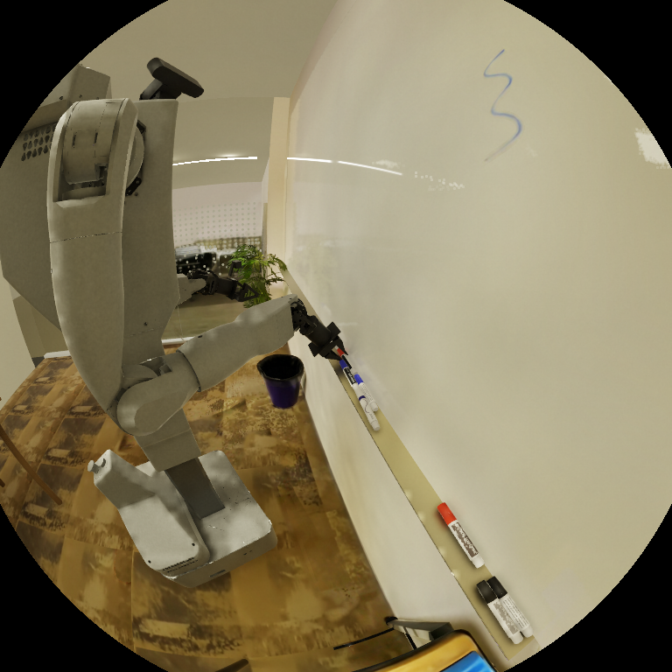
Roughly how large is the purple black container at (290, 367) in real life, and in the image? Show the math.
True span ≈ 37.7 cm
Edge pixels: (275, 354), (296, 403)
Apparent span = √((296 − 275)² + (403 − 354)²) = 53 px
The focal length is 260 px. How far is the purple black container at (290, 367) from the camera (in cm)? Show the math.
Distance = focal length × true span ÷ apparent span = 260 × 37.7 ÷ 53 = 184.9 cm
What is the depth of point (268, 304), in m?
0.60
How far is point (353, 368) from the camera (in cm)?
72.8
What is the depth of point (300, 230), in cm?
134.1
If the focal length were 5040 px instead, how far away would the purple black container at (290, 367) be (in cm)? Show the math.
Distance = focal length × true span ÷ apparent span = 5040 × 37.7 ÷ 53 = 3585.1 cm
